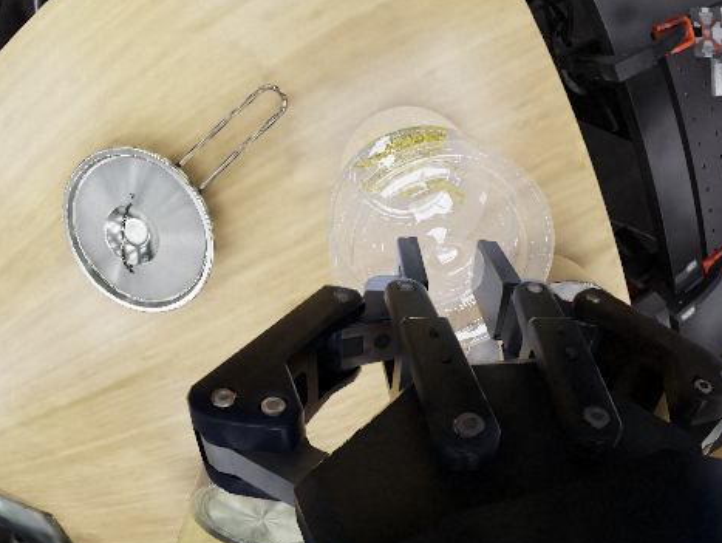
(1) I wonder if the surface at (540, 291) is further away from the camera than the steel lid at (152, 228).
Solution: no
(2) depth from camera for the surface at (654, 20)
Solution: approximately 29.0 cm
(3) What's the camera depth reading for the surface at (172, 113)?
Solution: approximately 26.8 cm
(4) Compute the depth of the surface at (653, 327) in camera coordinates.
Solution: approximately 10.7 cm
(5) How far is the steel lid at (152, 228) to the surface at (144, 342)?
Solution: approximately 12.6 cm
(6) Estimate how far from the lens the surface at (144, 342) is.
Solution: approximately 35.4 cm
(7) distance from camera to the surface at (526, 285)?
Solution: approximately 12.9 cm
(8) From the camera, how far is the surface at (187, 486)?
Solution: approximately 44.8 cm
